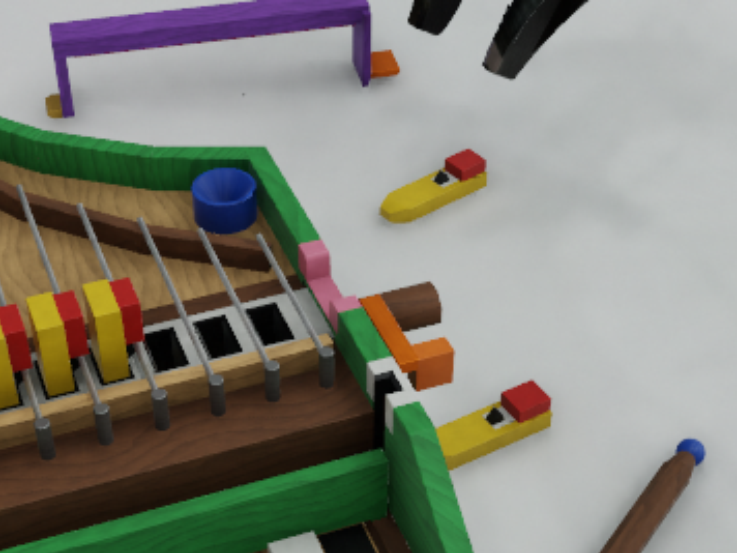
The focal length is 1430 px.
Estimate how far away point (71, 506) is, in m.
0.405
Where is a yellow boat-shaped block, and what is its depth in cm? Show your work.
Position in the image: (433, 195)
Endpoints: (379, 213), (486, 162)
Span in pixels = sqrt((486 - 379)**2 + (213 - 162)**2) = 119 px
Actual span ~ 5.7 cm
Depth = focal length * actual span / span in pixels = 1430 * 5.7 / 119 = 68.5 cm
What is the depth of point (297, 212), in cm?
46.9
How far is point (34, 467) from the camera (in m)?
0.408
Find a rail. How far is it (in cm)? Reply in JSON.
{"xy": [168, 25], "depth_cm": 70.8}
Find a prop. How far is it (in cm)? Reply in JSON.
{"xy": [655, 504], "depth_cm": 51.6}
